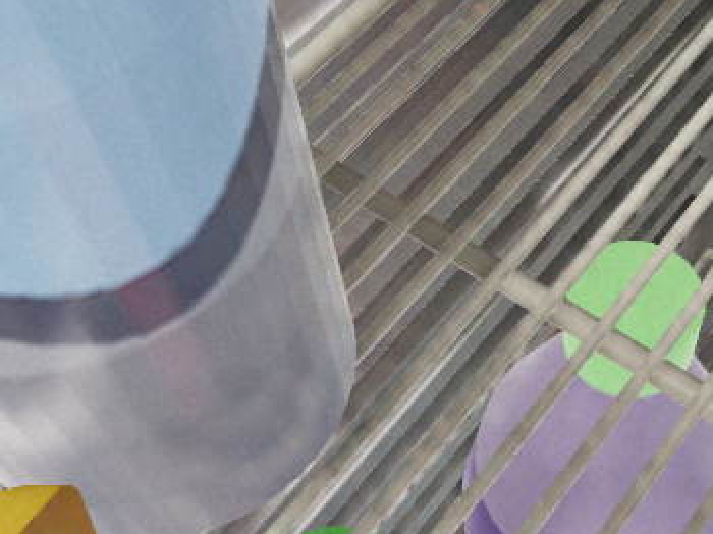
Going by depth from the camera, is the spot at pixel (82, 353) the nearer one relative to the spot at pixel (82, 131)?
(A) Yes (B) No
(B) No
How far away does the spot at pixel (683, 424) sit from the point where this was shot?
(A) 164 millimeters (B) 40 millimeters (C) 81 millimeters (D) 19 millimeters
(A) 164 millimeters
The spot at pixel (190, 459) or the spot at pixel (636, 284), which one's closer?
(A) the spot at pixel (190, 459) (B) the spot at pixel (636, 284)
(A) the spot at pixel (190, 459)
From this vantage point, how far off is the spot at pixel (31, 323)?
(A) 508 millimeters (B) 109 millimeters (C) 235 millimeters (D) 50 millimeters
(B) 109 millimeters
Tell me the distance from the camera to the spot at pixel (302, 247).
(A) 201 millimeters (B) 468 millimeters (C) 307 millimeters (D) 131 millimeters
(D) 131 millimeters
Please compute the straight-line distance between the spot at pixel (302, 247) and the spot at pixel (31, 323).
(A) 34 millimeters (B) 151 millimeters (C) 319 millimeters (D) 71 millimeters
(A) 34 millimeters
